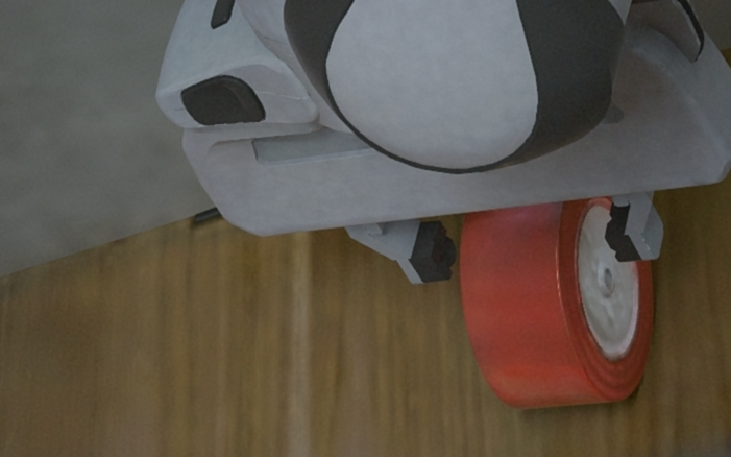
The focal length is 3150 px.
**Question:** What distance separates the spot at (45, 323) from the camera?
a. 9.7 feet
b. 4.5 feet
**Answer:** b

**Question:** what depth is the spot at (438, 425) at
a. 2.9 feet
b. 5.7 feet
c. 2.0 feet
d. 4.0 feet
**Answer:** d

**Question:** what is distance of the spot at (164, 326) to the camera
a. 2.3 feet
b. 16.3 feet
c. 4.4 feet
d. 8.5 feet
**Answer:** c

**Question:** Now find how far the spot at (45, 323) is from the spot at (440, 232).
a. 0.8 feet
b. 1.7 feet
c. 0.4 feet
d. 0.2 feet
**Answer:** a

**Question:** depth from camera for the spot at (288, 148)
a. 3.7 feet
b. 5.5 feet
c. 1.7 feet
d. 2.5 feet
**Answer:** a

